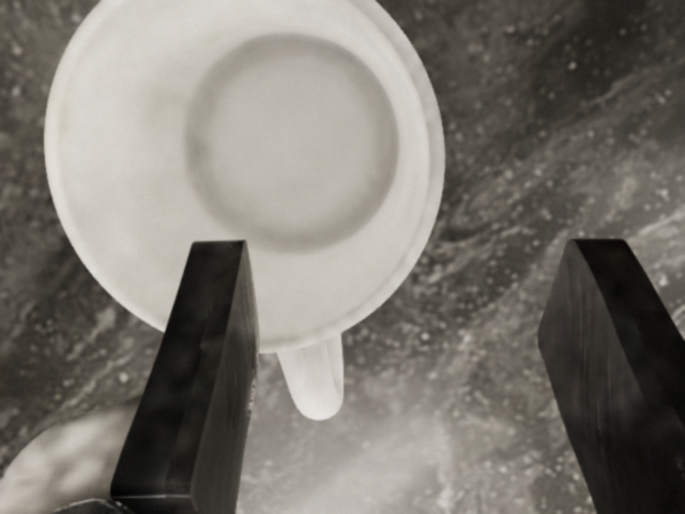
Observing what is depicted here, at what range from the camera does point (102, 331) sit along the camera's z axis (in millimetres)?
215

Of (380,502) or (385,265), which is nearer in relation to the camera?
(385,265)

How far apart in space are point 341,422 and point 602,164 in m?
0.137

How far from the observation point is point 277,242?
0.633 feet

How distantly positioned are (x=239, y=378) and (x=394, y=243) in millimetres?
69

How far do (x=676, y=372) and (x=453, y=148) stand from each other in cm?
14.5

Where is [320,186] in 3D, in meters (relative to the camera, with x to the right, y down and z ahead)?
(-0.008, -0.024, 0.191)

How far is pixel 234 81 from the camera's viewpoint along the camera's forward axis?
183 millimetres

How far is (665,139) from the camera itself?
0.190 m

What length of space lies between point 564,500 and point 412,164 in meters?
0.168

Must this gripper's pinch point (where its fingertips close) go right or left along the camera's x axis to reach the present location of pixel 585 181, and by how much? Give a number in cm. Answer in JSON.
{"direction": "right", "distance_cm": 7.7}

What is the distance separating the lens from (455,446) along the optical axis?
22.2 centimetres

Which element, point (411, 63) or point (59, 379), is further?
point (59, 379)

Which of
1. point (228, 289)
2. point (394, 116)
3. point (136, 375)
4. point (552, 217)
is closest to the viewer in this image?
point (228, 289)

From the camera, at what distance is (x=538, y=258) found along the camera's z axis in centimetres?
20.2

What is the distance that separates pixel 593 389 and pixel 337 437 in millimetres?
169

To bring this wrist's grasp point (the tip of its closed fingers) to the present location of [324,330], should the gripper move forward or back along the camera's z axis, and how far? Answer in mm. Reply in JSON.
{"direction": "forward", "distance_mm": 30}

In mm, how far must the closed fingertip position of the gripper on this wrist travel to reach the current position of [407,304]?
125

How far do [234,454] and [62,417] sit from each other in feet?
0.637

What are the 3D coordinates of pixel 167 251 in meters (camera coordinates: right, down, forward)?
(-0.045, -0.002, 0.142)

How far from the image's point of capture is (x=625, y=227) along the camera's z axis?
198mm

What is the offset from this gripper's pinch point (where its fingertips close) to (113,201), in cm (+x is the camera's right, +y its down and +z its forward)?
(-6.2, -1.7, 4.5)

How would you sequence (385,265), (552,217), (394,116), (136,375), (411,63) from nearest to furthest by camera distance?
(411,63) < (385,265) < (394,116) < (552,217) < (136,375)

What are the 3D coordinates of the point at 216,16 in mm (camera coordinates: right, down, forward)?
(-31, -59, 135)

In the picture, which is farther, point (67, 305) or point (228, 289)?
point (67, 305)

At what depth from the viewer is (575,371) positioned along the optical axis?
74mm

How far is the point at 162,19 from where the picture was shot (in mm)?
119
